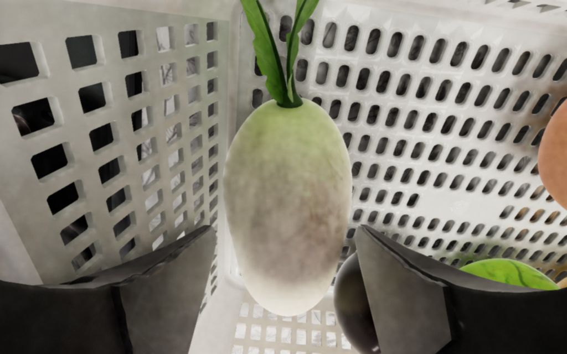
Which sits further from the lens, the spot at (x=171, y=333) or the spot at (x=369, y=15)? The spot at (x=369, y=15)
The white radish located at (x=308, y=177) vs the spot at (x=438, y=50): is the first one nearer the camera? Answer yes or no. Yes
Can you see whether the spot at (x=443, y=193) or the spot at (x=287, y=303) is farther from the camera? The spot at (x=443, y=193)
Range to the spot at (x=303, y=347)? 196 mm
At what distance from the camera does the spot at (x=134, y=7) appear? 72 mm
